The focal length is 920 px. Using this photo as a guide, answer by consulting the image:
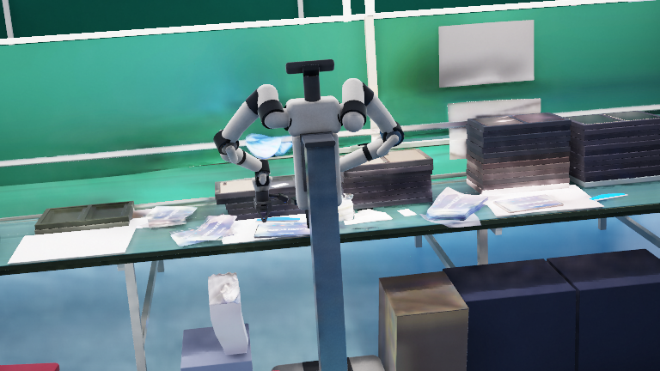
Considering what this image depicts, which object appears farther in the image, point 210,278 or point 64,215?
point 64,215

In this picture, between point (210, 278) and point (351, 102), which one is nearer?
point (351, 102)

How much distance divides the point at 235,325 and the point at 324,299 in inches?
17.56

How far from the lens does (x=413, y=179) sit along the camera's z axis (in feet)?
13.402

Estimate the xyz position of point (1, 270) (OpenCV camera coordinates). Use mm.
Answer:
(-1312, 338, 3665)

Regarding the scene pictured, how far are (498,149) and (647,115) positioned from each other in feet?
2.510

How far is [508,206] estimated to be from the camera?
3959 mm

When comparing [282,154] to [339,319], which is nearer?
[339,319]

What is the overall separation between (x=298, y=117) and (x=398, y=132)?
45.0cm

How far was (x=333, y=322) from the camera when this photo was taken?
3453 mm

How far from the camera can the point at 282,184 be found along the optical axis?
4.183 meters

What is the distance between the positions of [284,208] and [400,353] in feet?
2.746

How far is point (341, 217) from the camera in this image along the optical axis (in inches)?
155.46

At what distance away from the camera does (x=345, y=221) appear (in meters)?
3.939

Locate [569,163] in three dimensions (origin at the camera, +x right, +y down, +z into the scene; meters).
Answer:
(1.086, -0.099, 4.167)

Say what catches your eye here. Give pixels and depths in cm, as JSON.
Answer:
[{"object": "tall white container", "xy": [235, 339], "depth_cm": 368.3}]

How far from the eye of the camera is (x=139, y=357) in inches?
163.46

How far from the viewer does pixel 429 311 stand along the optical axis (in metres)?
3.622
